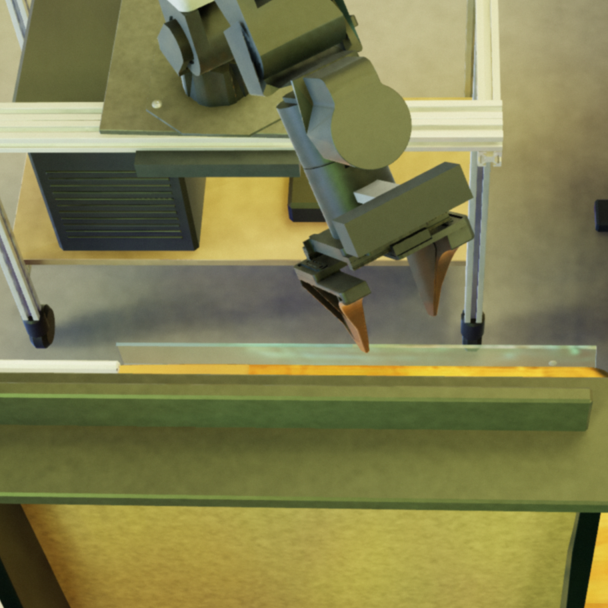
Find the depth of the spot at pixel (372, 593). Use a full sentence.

The distance from the camera to the spot at pixel (372, 593) comes out to 1.016 metres.

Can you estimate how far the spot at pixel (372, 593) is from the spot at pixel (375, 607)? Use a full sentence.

The estimated distance from the spot at pixel (372, 593) to the spot at pixel (375, 607) is 0.023 metres.

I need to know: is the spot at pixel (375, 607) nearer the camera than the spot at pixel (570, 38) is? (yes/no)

Yes

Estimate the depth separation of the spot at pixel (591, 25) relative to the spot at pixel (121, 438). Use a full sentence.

The spot at pixel (591, 25) is farther from the camera than the spot at pixel (121, 438) by 1.326 metres.

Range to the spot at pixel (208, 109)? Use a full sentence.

The depth of the spot at pixel (208, 109) is 1.330 metres.

